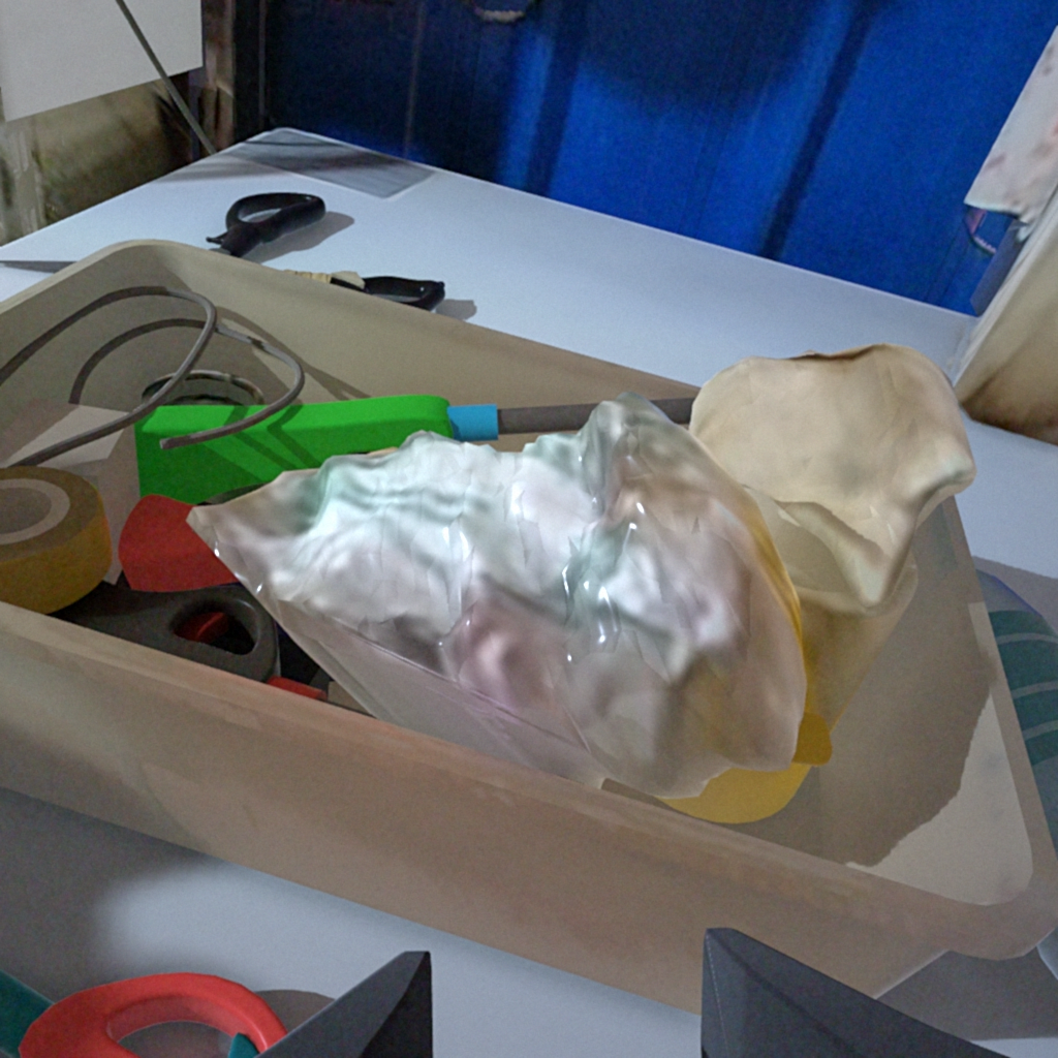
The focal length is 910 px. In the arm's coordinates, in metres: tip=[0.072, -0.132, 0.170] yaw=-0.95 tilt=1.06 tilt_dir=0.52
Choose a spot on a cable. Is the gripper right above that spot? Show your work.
Cable: pixel (240, 427)
Where the gripper would land: below the picture
Gap right in the picture ≈ -0.082 m
Gap up in the picture ≈ 0.202 m
Picture right, in the arm's axes = (cos(yaw), sin(yaw)) = (cos(-0.95), sin(-0.95)) = (0.582, -0.813)
Picture up, in the arm's axes = (-sin(yaw), cos(yaw)) = (0.813, 0.582)
Move = gap right × picture right + gap up × picture up = -0.082 × (0.582, -0.813) + 0.202 × (0.813, 0.582) = (0.117, 0.184) m
Goal = tip + move = (0.072, -0.132) + (0.117, 0.184) = (0.189, 0.052) m
Length of the move = √(0.117² + 0.184²) = 0.218 m
Lined up (within 0.02 m)? 0.218 ≥ 0.02, so no
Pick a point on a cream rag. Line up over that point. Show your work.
Cream rag: pixel (831, 437)
Where the gripper would land: below the picture
Gap right in the picture ≈ 0.084 m
Gap up in the picture ≈ 0.170 m
Picture right, in the arm's axes = (cos(yaw), sin(yaw)) = (cos(-0.95), sin(-0.95)) = (0.582, -0.813)
Picture up, in the arm's axes = (-sin(yaw), cos(yaw)) = (0.813, 0.582)
Move = gap right × picture right + gap up × picture up = 0.084 × (0.582, -0.813) + 0.170 × (0.813, 0.582) = (0.187, 0.031) m
Goal = tip + move = (0.072, -0.132) + (0.187, 0.031) = (0.259, -0.101) m
Length of the move = √(0.187² + 0.031²) = 0.190 m
Lined up to begin with (within 0.02 m)? 0.190 ≥ 0.02, so no
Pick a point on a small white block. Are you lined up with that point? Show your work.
Small white block: pixel (61, 444)
Where the gripper would land: below the picture
Gap right in the picture ≈ -0.122 m
Gap up in the picture ≈ 0.171 m
Picture right, in the arm's axes = (cos(yaw), sin(yaw)) = (cos(-0.95), sin(-0.95)) = (0.582, -0.813)
Picture up, in the arm's axes = (-sin(yaw), cos(yaw)) = (0.813, 0.582)
Move = gap right × picture right + gap up × picture up = -0.122 × (0.582, -0.813) + 0.171 × (0.813, 0.582) = (0.068, 0.199) m
Goal = tip + move = (0.072, -0.132) + (0.068, 0.199) = (0.140, 0.067) m
Length of the move = √(0.068² + 0.199²) = 0.210 m
Lined up (within 0.02 m)? 0.210 ≥ 0.02, so no
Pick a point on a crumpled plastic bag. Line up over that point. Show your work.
Crumpled plastic bag: pixel (366, 562)
Where the gripper would land: below the picture
Gap right in the picture ≈ -0.031 m
Gap up in the picture ≈ 0.102 m
Picture right, in the arm's axes = (cos(yaw), sin(yaw)) = (cos(-0.95), sin(-0.95)) = (0.582, -0.813)
Picture up, in the arm's axes = (-sin(yaw), cos(yaw)) = (0.813, 0.582)
Move = gap right × picture right + gap up × picture up = -0.031 × (0.582, -0.813) + 0.102 × (0.813, 0.582) = (0.065, 0.085) m
Goal = tip + move = (0.072, -0.132) + (0.065, 0.085) = (0.137, -0.047) m
Length of the move = √(0.065² + 0.085²) = 0.107 m
Lined up to begin with (within 0.02 m)? 0.107 ≥ 0.02, so no
